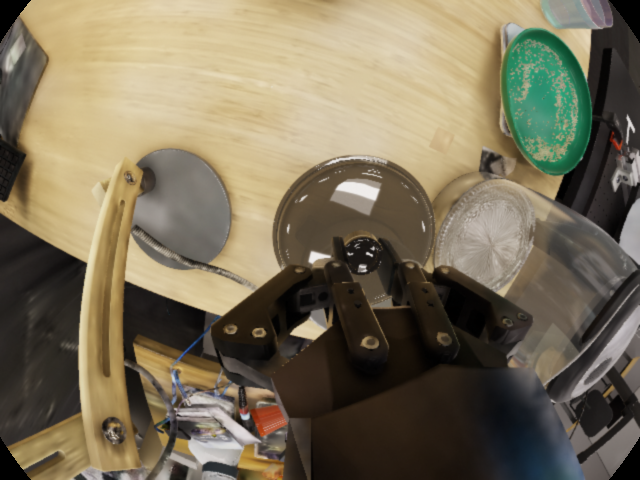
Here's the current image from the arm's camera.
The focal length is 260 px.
(1) vertical offset, wrist-cam image, gripper line to the desk lamp @ (x=183, y=209)
Solution: Up 0.4cm
(2) State the lateral offset of the cord @ (x=198, y=264) with respect to the gripper tips.
Solution: Left 14.2cm
(3) What move do the gripper fingers need, in their own frame, to reach the green plate @ (x=570, y=157)?
Solution: Right 31.1cm / up 9.0cm / forward 8.6cm
(4) Tell me the up/down offset of the cord @ (x=198, y=264) relative to the end effector's line of sight in the wrist image.
Solution: Down 3.7cm
(5) Is the desk lamp @ (x=183, y=209) leftward or rightward of the gripper?
Solution: Left
